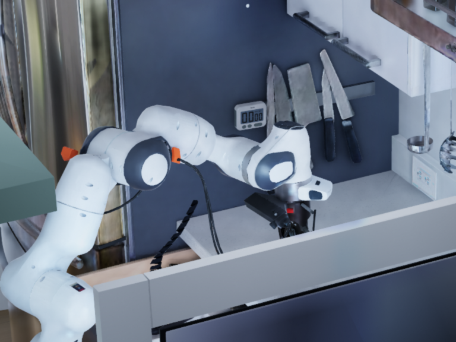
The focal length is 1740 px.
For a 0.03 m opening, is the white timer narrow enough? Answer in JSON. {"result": false}
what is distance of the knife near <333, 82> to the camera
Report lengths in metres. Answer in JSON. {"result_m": 4.45}
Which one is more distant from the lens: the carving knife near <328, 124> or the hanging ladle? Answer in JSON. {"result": "carving knife"}
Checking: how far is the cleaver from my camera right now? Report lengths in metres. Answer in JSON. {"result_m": 4.45}
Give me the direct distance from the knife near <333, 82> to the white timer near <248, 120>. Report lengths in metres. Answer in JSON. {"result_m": 0.26}
